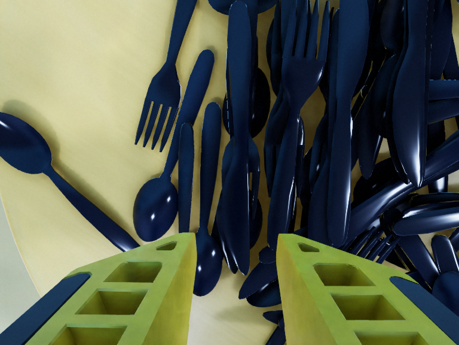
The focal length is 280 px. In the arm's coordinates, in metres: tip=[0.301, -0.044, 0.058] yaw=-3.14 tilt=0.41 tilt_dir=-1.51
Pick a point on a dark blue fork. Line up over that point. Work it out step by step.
Dark blue fork: at (168, 90)
Spot straight below the gripper: (237, 193)
Gap right in the image ~ -0.047 m
Gap up in the image ~ 0.064 m
Image right, in the arm's axes = (cos(yaw), sin(yaw)) = (cos(-3.14), sin(-3.14)) = (-1.000, -0.002)
Image up, in the arm's axes = (-sin(yaw), cos(yaw)) = (0.002, -1.000)
Move = gap right * image right + gap up * image up = -0.047 * (-1.000, -0.002) + 0.064 * (0.002, -1.000) = (0.047, -0.064) m
New position = tip + move = (0.301, -0.044) + (0.047, -0.064) = (0.348, -0.108) m
Distance to move = sqrt(0.047**2 + (-0.064)**2) = 0.079 m
Lined up to begin with (within 0.02 m)? 0.079 >= 0.02, so no
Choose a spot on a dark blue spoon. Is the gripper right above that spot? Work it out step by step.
Dark blue spoon: at (156, 222)
Spot straight below the gripper: (237, 193)
Gap right in the image ~ -0.057 m
Gap up in the image ~ -0.026 m
Image right, in the arm's axes = (cos(yaw), sin(yaw)) = (cos(-3.14), sin(-3.14)) = (-1.000, -0.002)
Image up, in the arm's axes = (-sin(yaw), cos(yaw)) = (0.002, -1.000)
Move = gap right * image right + gap up * image up = -0.057 * (-1.000, -0.002) + (-0.026) * (0.002, -1.000) = (0.057, 0.026) m
New position = tip + move = (0.301, -0.044) + (0.057, 0.026) = (0.358, -0.018) m
Distance to move = sqrt(0.057**2 + 0.026**2) = 0.063 m
Lined up (within 0.02 m)? 0.063 >= 0.02, so no
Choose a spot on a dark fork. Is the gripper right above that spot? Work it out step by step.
Dark fork: at (254, 168)
Spot straight below the gripper: (237, 193)
Gap right in the image ~ 0.010 m
Gap up in the image ~ 0.015 m
Image right, in the arm's axes = (cos(yaw), sin(yaw)) = (cos(-3.14), sin(-3.14)) = (-1.000, -0.002)
Image up, in the arm's axes = (-sin(yaw), cos(yaw)) = (0.002, -1.000)
Move = gap right * image right + gap up * image up = 0.010 * (-1.000, -0.002) + 0.015 * (0.002, -1.000) = (-0.010, -0.015) m
New position = tip + move = (0.301, -0.044) + (-0.010, -0.015) = (0.291, -0.059) m
Distance to move = sqrt((-0.010)**2 + (-0.015)**2) = 0.018 m
Lined up (within 0.02 m)? 0.018 < 0.02, so yes
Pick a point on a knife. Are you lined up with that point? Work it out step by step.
Knife: at (236, 51)
Spot straight below the gripper: (237, 193)
Gap right in the image ~ -0.001 m
Gap up in the image ~ 0.082 m
Image right, in the arm's axes = (cos(yaw), sin(yaw)) = (cos(-3.14), sin(-3.14)) = (-1.000, -0.002)
Image up, in the arm's axes = (-sin(yaw), cos(yaw)) = (0.002, -1.000)
Move = gap right * image right + gap up * image up = -0.001 * (-1.000, -0.002) + 0.082 * (0.002, -1.000) = (0.001, -0.082) m
New position = tip + move = (0.301, -0.044) + (0.001, -0.082) = (0.302, -0.126) m
Distance to move = sqrt(0.001**2 + (-0.082)**2) = 0.082 m
Lined up (within 0.02 m)? 0.082 >= 0.02, so no
